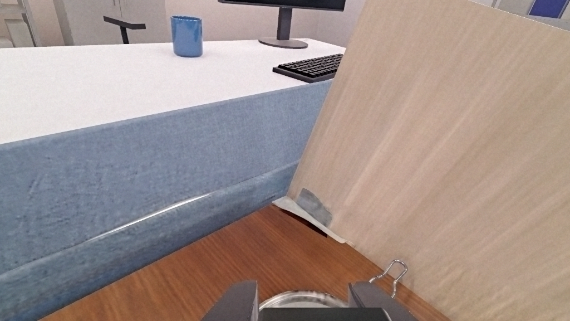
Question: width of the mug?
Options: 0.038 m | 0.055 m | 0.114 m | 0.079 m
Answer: 0.079 m

